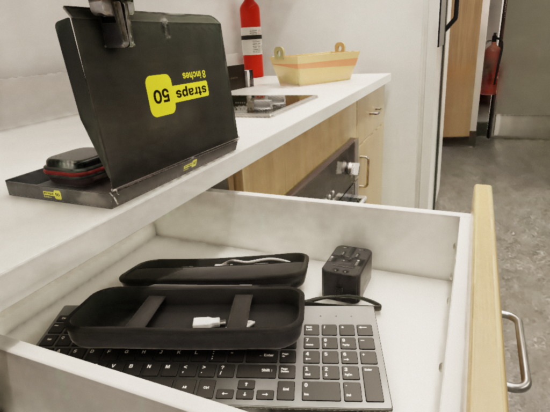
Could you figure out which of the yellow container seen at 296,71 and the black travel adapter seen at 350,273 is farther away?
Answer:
the yellow container
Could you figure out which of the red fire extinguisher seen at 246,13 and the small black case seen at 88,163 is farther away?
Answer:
the red fire extinguisher
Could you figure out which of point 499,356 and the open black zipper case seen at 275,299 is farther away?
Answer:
the open black zipper case seen at 275,299
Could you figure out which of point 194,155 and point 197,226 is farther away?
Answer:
point 197,226
